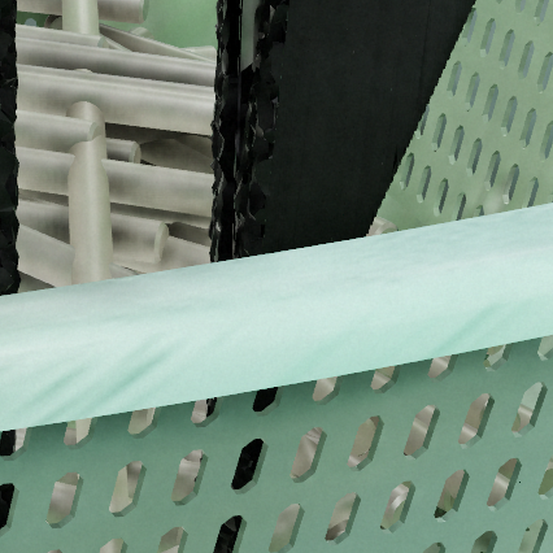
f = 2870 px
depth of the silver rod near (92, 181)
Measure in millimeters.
around 418 mm
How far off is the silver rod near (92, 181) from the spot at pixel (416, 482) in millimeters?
around 148 mm
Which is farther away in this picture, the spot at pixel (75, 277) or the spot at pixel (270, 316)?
the spot at pixel (75, 277)
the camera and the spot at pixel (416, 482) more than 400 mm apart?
no
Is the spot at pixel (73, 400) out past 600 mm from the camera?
no
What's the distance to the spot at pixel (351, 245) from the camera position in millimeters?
around 251 mm
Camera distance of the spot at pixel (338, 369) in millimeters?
around 242 mm
